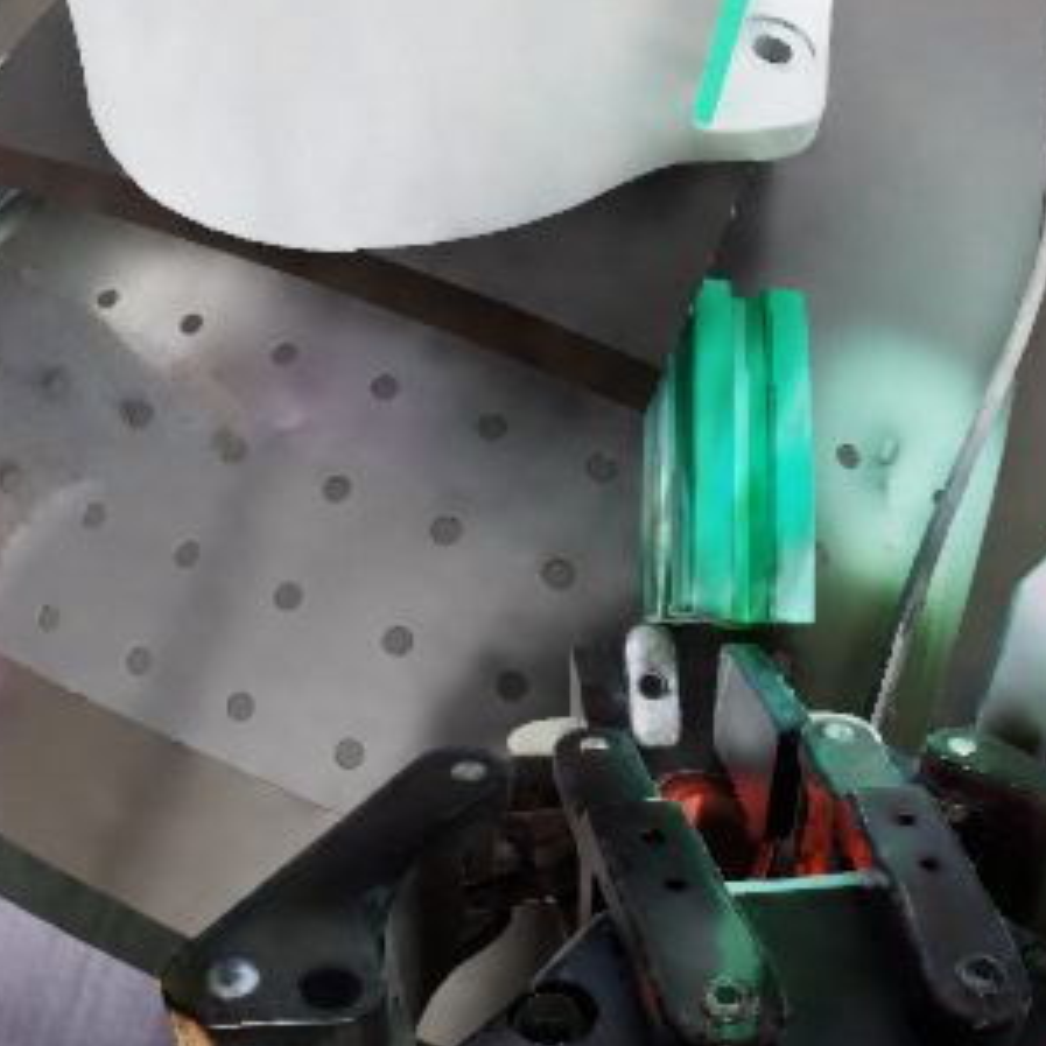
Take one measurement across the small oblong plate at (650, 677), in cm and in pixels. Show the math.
Actual span ≈ 2.6 cm
Endpoints: (647, 622), (656, 748)
Span in the image = sqrt((656 - 647)^2 + (748 - 622)^2) = 126 px
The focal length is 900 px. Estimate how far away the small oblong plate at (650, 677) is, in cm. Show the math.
Distance = focal length * actual span / span in the image = 900 * 2.6 / 126 = 18.6 cm
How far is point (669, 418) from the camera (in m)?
0.185
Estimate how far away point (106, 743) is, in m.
0.197
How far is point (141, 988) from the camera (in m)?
0.998
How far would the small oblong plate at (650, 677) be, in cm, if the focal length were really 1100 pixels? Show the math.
Distance = focal length * actual span / span in the image = 1100 * 2.6 / 126 = 22.7 cm
